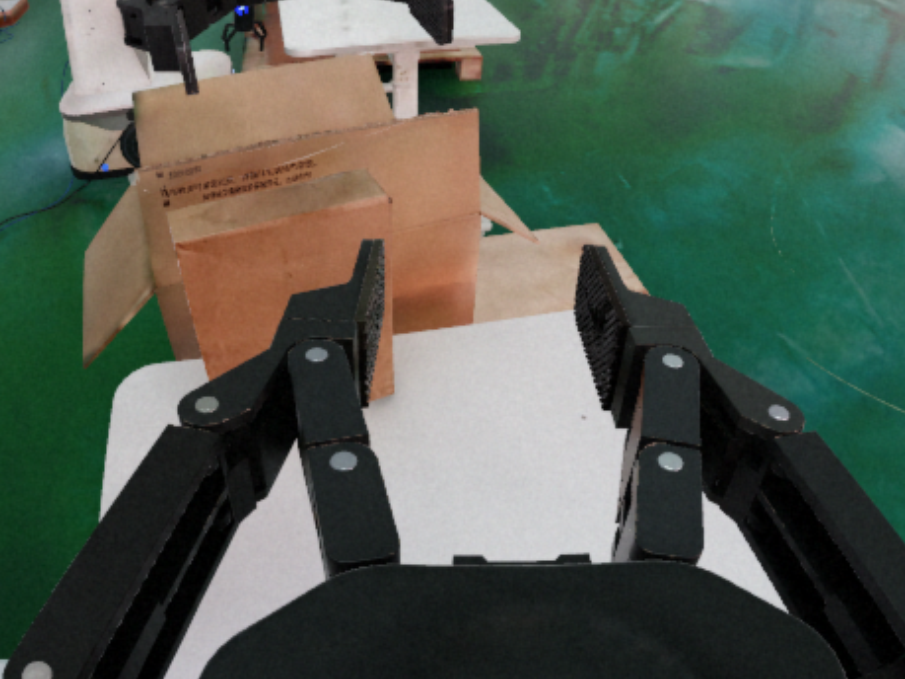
[request] whats the distance to the point at <225, 227> from the gripper fingers
Report lengths in centimetres.
[reply] 38.3
